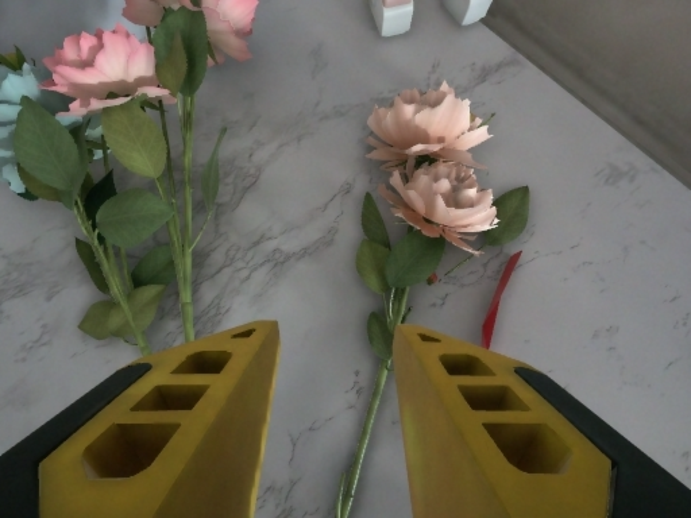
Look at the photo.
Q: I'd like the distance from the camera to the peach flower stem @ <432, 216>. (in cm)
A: 17.2 centimeters
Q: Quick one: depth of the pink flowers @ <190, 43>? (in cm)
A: 18.4 centimeters
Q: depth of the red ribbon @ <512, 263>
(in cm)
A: 19.9 centimeters
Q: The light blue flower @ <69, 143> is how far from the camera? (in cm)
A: 17.8 centimeters
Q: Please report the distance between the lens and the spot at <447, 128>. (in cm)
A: 17.8 centimeters
